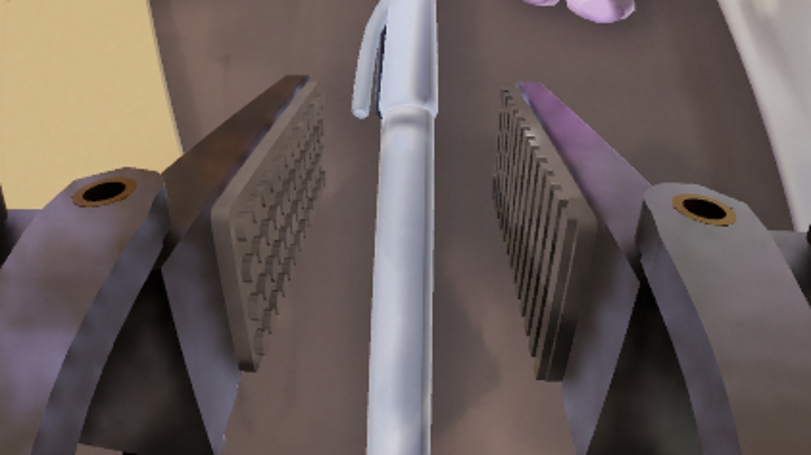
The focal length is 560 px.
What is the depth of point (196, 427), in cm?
5.0
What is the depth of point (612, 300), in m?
0.049
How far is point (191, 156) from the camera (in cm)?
6.3
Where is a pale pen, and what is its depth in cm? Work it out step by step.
Pixel: (406, 438)
Opposite edges: (374, 259), (432, 260)
Size in pixels = sqrt((432 - 374)^2 + (260 - 259)^2) = 58 px
Actual size: about 1.1 cm
Distance from the camera = focal length * actual size / size in pixels = 560 * 1.1 / 58 = 10.6 cm
